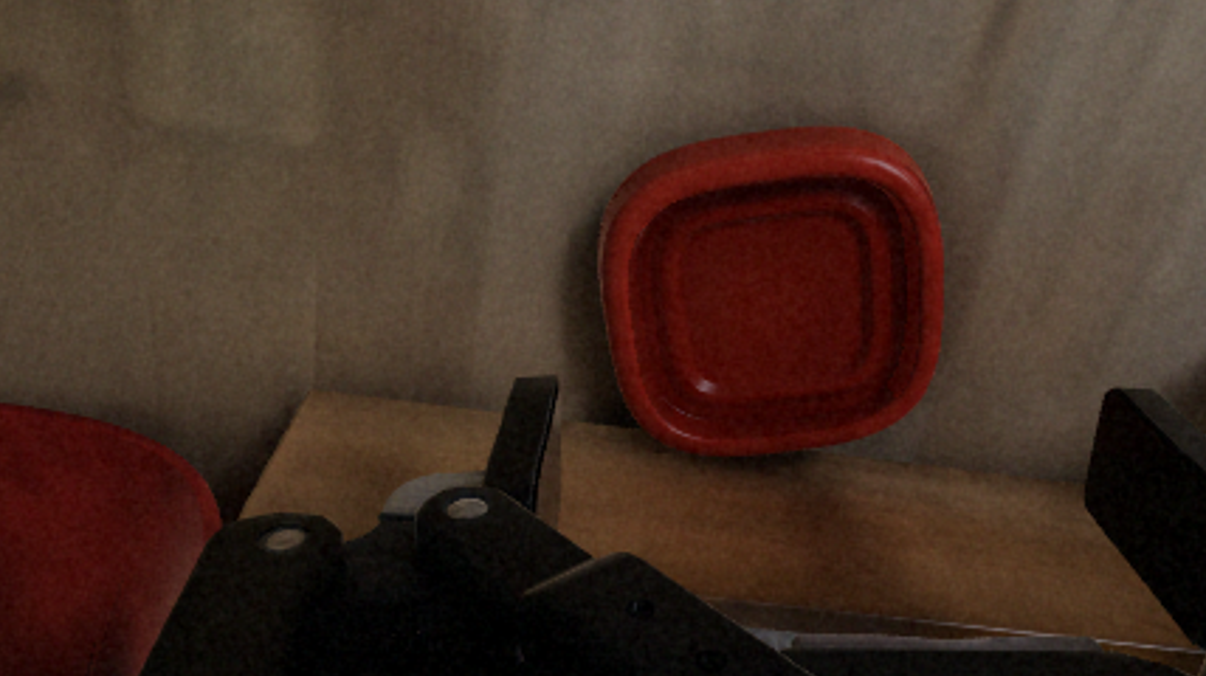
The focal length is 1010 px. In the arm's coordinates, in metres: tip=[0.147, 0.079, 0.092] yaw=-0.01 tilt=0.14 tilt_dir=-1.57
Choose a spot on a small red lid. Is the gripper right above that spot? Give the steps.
Small red lid: pixel (824, 316)
Spot straight below the gripper: (783, 309)
Gap right in the picture ≈ 0.009 m
Gap up in the picture ≈ -0.001 m
Picture right, in the arm's axes = (cos(yaw), sin(yaw)) = (cos(-0.01), sin(-0.01)) = (1.000, -0.010)
Picture up, in the arm's axes = (-sin(yaw), cos(yaw)) = (0.010, 1.000)
Move = gap right · picture right + gap up · picture up = 0.009 · (1.000, -0.010) + (-0.001) · (0.010, 1.000) = (0.009, -0.001) m
New position = tip + move = (0.147, 0.079) + (0.009, -0.001) = (0.156, 0.078) m
Distance to move = √(0.009² + (-0.001)²) = 0.009 m
Lined up (within 0.02 m)? 0.009 < 0.02, so yes
